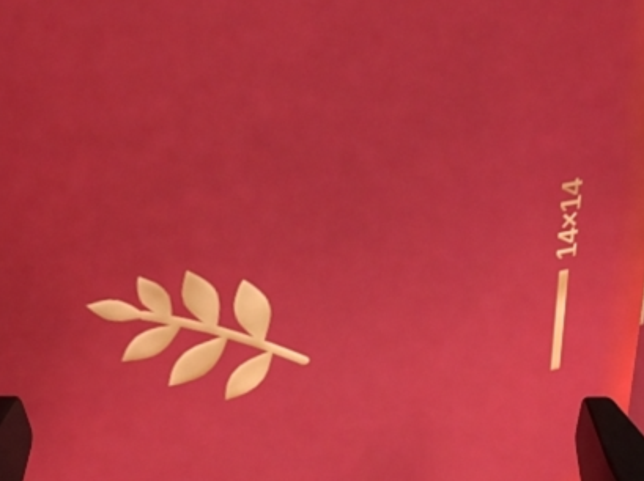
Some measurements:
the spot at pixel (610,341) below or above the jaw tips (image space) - Above
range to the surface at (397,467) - 17 centimeters
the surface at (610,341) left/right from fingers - Right by 6 centimeters
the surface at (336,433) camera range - 17 centimeters
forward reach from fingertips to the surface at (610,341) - 4 centimeters
